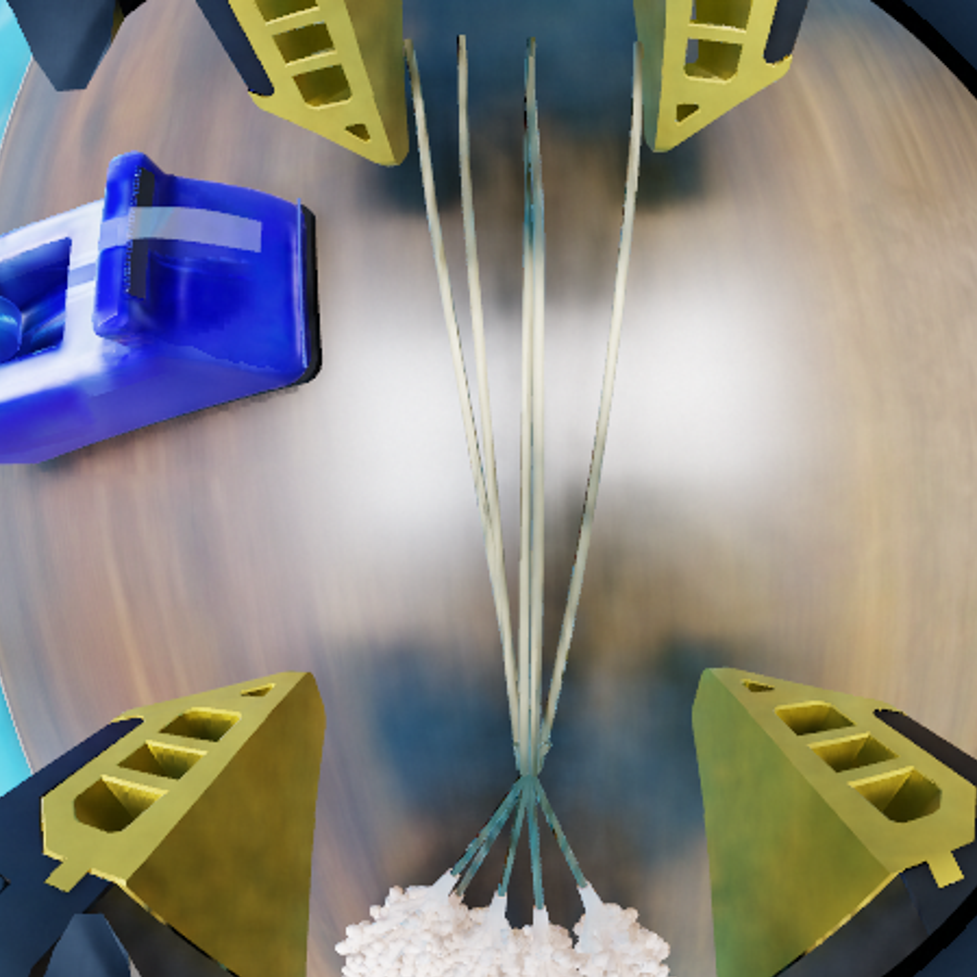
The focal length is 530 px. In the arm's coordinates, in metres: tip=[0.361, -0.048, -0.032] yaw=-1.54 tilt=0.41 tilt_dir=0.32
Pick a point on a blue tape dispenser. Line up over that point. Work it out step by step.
Blue tape dispenser: pixel (140, 299)
Where the gripper would land: (512, 680)
Offset right in the picture ≈ -0.072 m
Offset up in the picture ≈ 0.077 m
Picture right, in the arm's axes = (cos(yaw), sin(yaw)) = (cos(-1.54), sin(-1.54)) = (0.031, -1.000)
Picture up, in the arm's axes = (-sin(yaw), cos(yaw)) = (1.000, 0.031)
Move = offset right × picture right + offset up × picture up = -0.072 × (0.031, -1.000) + 0.077 × (1.000, 0.031) = (0.075, 0.074) m
New position = tip + move = (0.361, -0.048) + (0.075, 0.074) = (0.436, 0.026) m
Length of the move = √(0.075² + 0.074²) = 0.105 m
Lined up already (within 0.02 m)? 0.105 ≥ 0.02, so no
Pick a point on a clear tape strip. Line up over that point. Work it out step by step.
Clear tape strip: pixel (164, 225)
Where the gripper would land: (512, 680)
Offset right in the picture ≈ -0.065 m
Offset up in the picture ≈ 0.091 m
Picture right, in the arm's axes = (cos(yaw), sin(yaw)) = (cos(-1.54), sin(-1.54)) = (0.031, -1.000)
Picture up, in the arm's axes = (-sin(yaw), cos(yaw)) = (1.000, 0.031)
Move = offset right × picture right + offset up × picture up = -0.065 × (0.031, -1.000) + 0.091 × (1.000, 0.031) = (0.089, 0.068) m
New position = tip + move = (0.361, -0.048) + (0.089, 0.068) = (0.450, 0.020) m
Length of the move = √(0.089² + 0.068²) = 0.112 m
Lined up already (within 0.02 m)? 0.112 ≥ 0.02, so no
